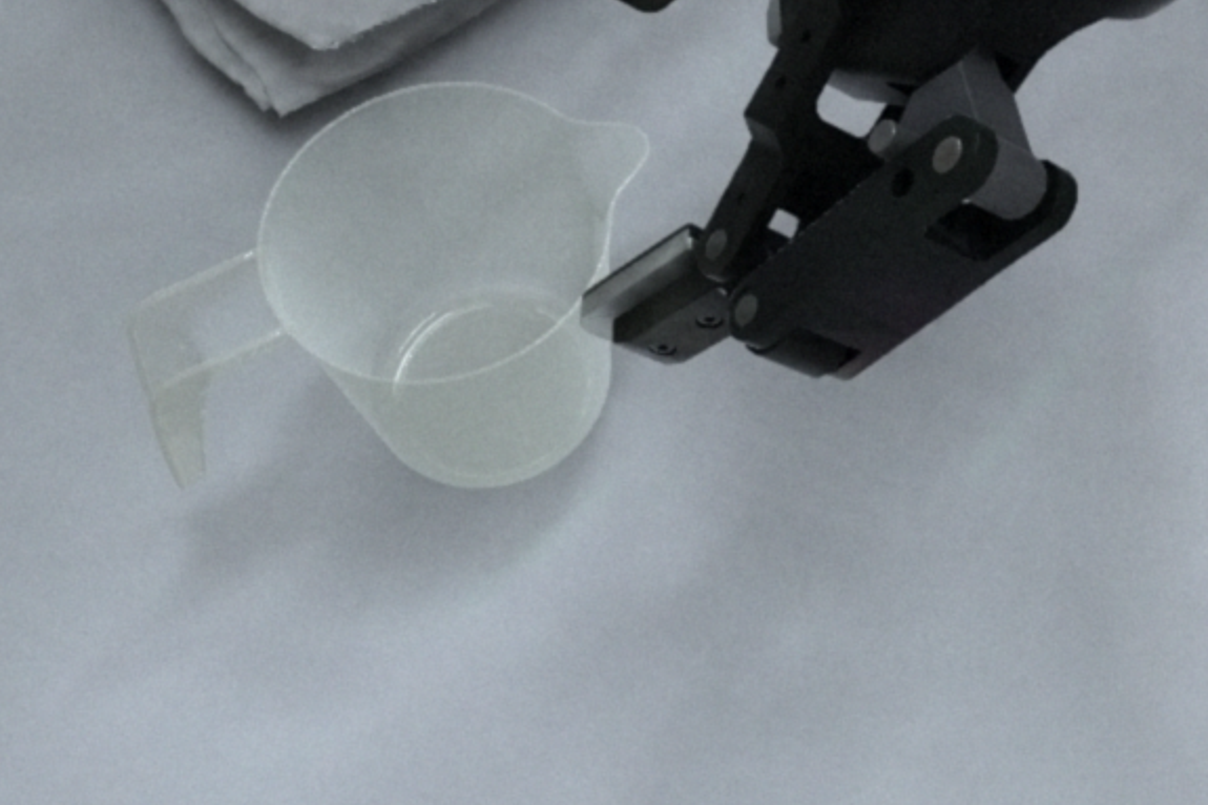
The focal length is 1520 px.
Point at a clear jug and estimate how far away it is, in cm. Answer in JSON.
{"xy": [490, 211], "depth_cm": 41.3}
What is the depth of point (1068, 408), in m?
0.414
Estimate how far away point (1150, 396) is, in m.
0.415
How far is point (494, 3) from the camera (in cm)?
50.2
